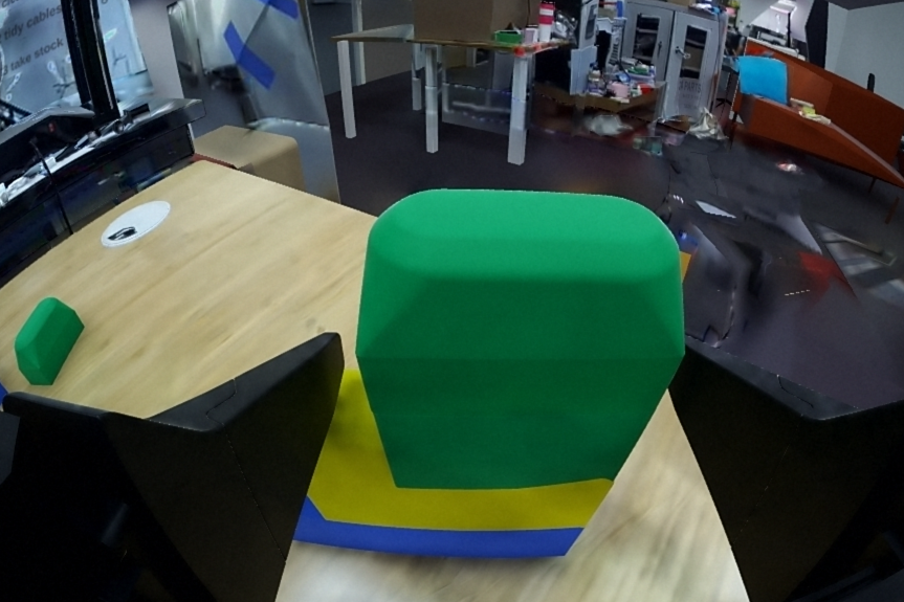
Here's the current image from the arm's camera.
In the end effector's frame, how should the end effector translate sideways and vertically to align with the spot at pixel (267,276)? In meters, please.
0.17 m to the left, 0.05 m down
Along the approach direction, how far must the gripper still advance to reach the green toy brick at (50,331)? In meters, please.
0.10 m
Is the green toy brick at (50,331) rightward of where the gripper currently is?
Nope
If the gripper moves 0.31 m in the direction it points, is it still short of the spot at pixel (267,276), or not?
Nope
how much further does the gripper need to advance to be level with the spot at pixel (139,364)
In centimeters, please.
10 cm
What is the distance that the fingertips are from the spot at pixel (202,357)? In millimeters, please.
231 mm
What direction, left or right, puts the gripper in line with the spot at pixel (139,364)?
Left
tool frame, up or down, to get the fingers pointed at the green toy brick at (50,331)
Down
